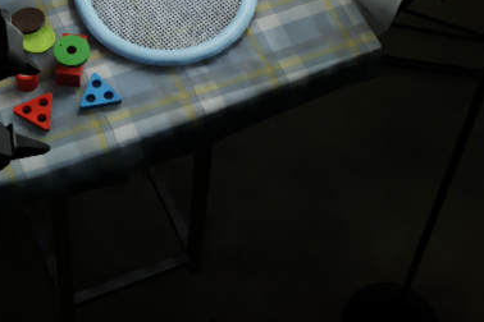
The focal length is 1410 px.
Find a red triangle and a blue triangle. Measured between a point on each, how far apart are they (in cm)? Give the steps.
Red triangle: at (31, 116), depth ≈ 167.5 cm
Blue triangle: at (96, 92), depth ≈ 169.2 cm
Gap across the image ≈ 8.3 cm
Depth gap = 169.2 - 167.5 = 1.7 cm
Distance = √(gap across the image² + depth gap²) = √(8.3² + 1.7²) = 8.5 cm
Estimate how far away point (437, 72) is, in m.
2.528
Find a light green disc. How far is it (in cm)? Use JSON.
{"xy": [45, 35], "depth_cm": 174.5}
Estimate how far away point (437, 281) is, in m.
2.359
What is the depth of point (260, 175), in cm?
248.0
